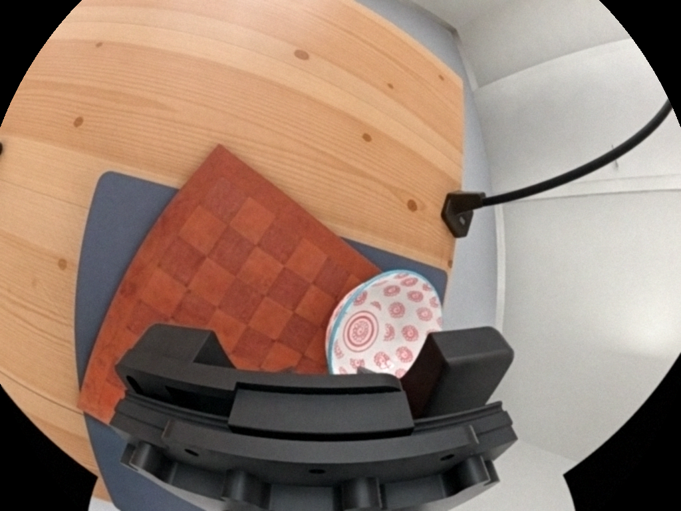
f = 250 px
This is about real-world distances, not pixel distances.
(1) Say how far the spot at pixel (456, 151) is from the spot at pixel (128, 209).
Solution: 0.401 m
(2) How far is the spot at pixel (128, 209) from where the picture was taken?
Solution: 0.145 m
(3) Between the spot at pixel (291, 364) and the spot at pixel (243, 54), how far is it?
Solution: 0.305 m
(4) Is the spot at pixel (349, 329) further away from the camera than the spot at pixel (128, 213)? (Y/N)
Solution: Y
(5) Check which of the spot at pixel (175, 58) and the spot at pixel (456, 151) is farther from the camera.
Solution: the spot at pixel (456, 151)
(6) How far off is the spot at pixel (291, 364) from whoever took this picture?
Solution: 0.211 m
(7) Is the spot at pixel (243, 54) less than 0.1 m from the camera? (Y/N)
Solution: N
